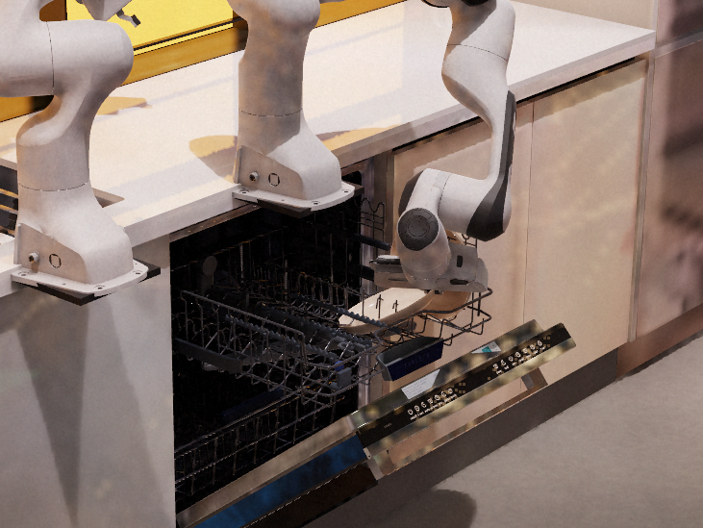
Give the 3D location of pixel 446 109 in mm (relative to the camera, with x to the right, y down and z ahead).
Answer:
(182, -297, 3989)

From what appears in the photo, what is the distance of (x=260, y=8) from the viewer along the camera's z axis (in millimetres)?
3409

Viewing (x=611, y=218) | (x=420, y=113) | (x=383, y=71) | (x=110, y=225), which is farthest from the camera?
(x=611, y=218)

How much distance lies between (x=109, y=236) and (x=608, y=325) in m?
1.820

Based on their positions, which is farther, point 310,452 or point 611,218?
point 611,218

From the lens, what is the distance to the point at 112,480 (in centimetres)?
353.0

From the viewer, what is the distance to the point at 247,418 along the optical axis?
3.913 meters

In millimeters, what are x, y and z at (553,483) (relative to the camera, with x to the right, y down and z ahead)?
(425, 462, 4386)

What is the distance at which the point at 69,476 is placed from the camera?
3.446 metres

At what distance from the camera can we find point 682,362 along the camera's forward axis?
4969 millimetres

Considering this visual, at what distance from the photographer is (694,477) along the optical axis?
4.418 m

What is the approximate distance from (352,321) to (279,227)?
41.4cm

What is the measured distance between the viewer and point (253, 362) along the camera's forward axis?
3.705 metres

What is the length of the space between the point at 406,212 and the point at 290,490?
0.504m

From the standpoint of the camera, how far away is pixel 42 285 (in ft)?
10.393

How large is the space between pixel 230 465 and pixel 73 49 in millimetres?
1222

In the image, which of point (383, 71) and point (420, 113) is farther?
point (383, 71)
